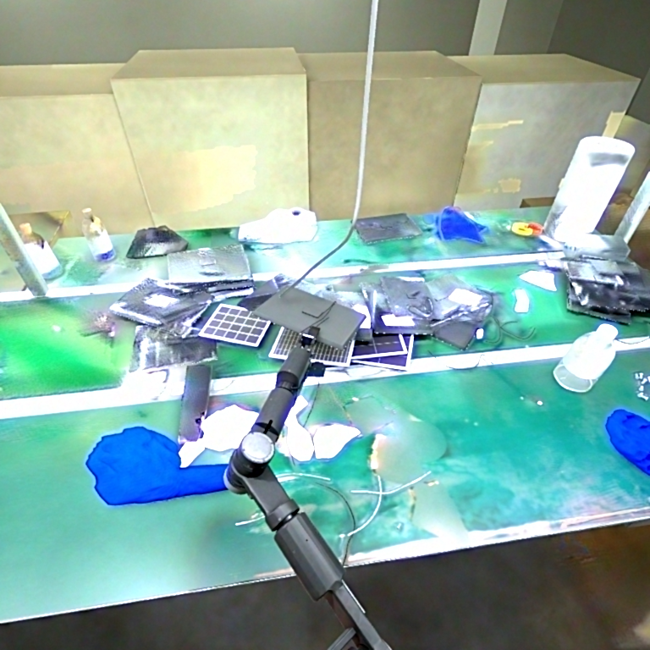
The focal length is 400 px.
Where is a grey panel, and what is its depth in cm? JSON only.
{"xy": [292, 316], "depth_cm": 94.2}
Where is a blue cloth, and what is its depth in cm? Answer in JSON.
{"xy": [454, 218], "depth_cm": 153.2}
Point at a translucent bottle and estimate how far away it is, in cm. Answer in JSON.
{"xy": [572, 368], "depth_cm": 94.9}
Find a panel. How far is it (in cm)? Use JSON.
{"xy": [400, 292], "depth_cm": 119.3}
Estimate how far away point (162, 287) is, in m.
1.202
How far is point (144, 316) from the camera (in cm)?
111.8
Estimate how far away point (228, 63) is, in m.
2.031
